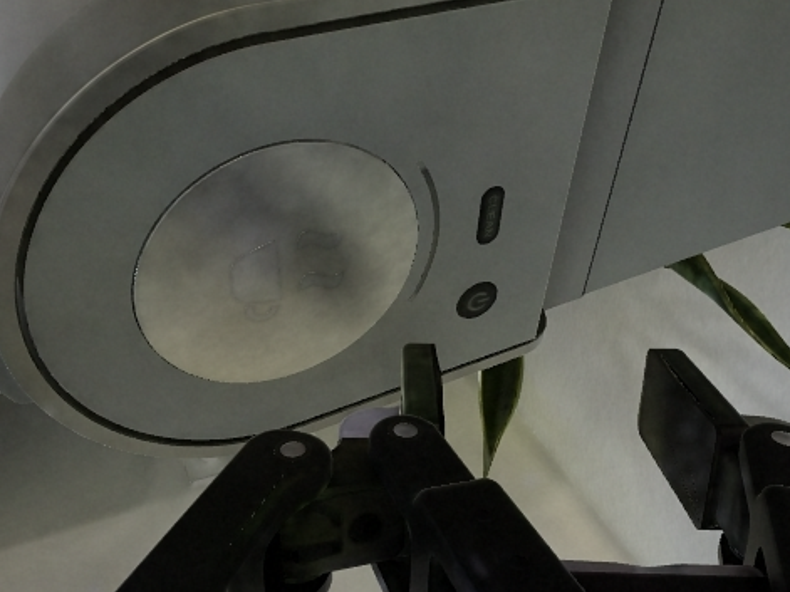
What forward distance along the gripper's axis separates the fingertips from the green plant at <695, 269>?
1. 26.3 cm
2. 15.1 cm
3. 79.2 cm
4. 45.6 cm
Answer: 2
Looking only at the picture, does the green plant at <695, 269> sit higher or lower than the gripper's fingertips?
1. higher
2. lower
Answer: 1
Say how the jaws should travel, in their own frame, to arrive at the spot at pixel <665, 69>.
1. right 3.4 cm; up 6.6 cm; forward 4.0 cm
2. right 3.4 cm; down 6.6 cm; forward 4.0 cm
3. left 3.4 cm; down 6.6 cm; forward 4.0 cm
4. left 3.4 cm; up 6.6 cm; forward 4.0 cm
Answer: 1
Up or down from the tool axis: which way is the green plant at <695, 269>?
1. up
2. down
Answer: 2
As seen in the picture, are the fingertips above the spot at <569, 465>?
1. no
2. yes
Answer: 2
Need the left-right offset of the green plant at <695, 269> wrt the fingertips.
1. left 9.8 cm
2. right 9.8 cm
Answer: 2
